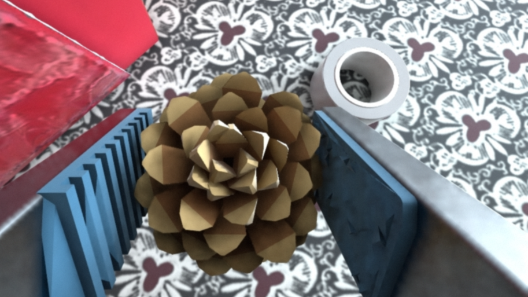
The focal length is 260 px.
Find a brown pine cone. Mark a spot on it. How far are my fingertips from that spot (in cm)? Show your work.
Where the fingertips would meet: pixel (230, 147), depth ≈ 7.6 cm
Brown pine cone: pixel (239, 215), depth ≈ 4.7 cm
Forward = object depth - fingertip depth = 4.7 - 7.6 = -2.9 cm
Right of the fingertips ≈ 0.2 cm
Down from the fingertips ≈ 1.1 cm
Total distance = √(forward² + right² + down²) = √((-2.9)² + 0.2² + 1.1²) = 3.1 cm
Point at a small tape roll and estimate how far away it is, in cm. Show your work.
Pixel: (349, 52)
Opposite edges: (318, 66), (408, 92)
Apparent size = √((408 - 318)² + (92 - 66)²) = 94 px
Physical size ≈ 4.1 cm
Distance = focal length · physical size / apparent size = 260 · 4.1 / 94 = 11.3 cm
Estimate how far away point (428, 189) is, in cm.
3.5
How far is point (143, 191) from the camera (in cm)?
5.9
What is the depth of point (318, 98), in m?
0.124
